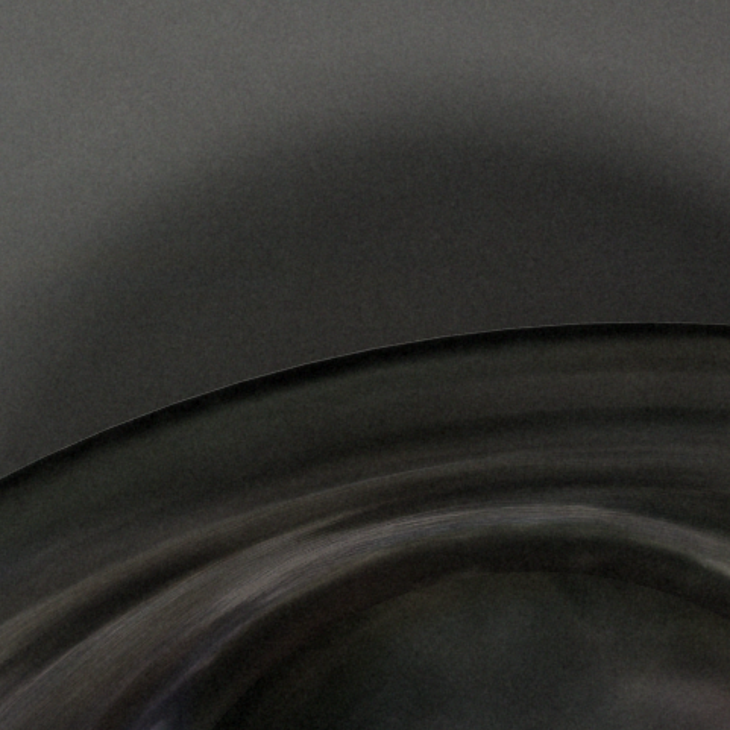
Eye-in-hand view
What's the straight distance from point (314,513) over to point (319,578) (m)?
0.048
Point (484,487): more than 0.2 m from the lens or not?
No
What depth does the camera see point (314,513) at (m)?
0.082
